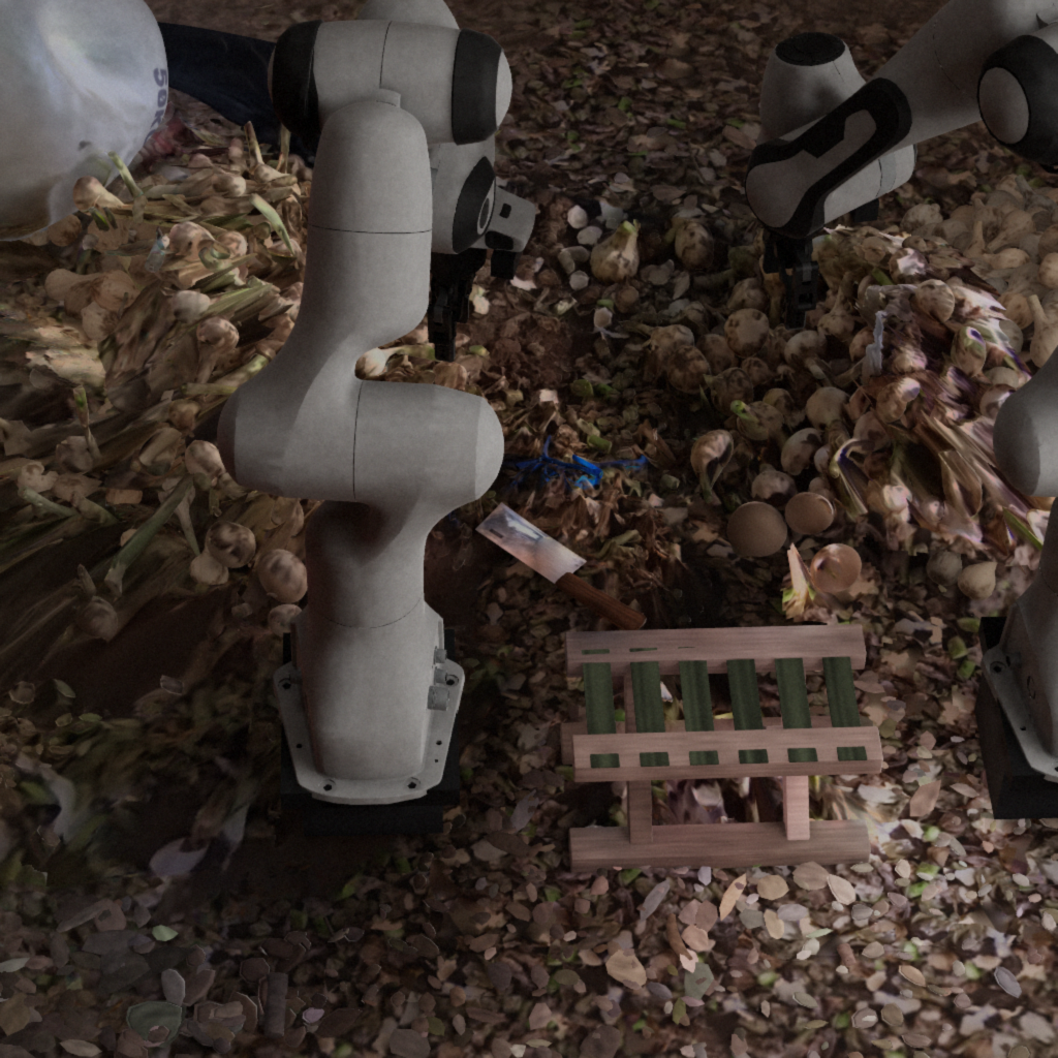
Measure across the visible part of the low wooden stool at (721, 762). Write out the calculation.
Physical span ≈ 23.9 cm
Opposite edges: (718, 628), (725, 867)
Span in the image = √((725 − 718)² + (867 − 628)²) = 239 px
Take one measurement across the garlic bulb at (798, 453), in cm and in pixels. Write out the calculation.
Physical span ≈ 5.6 cm
Opposite edges: (789, 473), (811, 427)
Span in the image = √((811 − 789)² + (473 − 427)²) = 51 px
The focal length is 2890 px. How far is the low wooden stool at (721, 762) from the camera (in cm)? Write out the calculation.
Depth = focal length × physical span ÷ span in the image = 2890 × 23.9 ÷ 239 = 289.0 cm
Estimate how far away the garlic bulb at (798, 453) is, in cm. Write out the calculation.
Depth = focal length × physical span ÷ span in the image = 2890 × 5.6 ÷ 51 = 317.3 cm
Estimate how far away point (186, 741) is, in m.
2.986
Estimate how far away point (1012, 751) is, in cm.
279.0
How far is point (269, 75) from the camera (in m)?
2.603
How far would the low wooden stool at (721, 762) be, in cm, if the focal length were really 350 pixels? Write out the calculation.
Depth = focal length × physical span ÷ span in the image = 350 × 23.9 ÷ 239 = 35.0 cm
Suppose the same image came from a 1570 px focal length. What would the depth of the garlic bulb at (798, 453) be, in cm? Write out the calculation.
Depth = focal length × physical span ÷ span in the image = 1570 × 5.6 ÷ 51 = 172.4 cm
